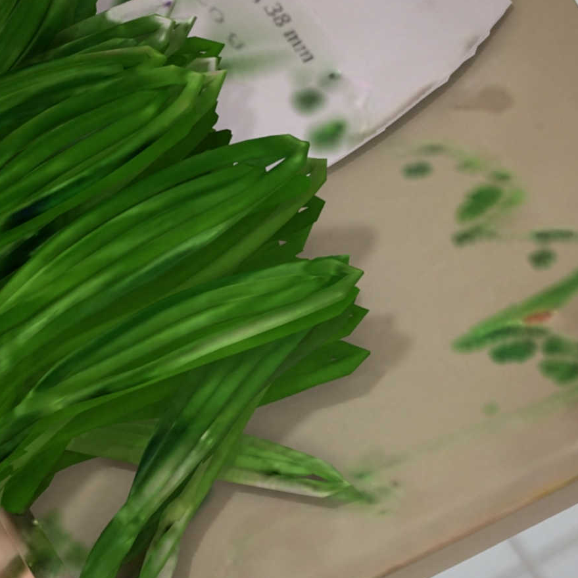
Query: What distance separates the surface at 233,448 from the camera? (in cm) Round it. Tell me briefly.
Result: About 78 cm from the camera.
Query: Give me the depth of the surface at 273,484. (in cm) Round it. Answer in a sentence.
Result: Its depth is about 78 cm.
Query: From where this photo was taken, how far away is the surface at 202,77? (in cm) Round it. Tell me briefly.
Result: Approximately 73 cm.
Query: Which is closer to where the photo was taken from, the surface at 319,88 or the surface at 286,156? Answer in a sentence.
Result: The surface at 286,156 is nearer the lens.
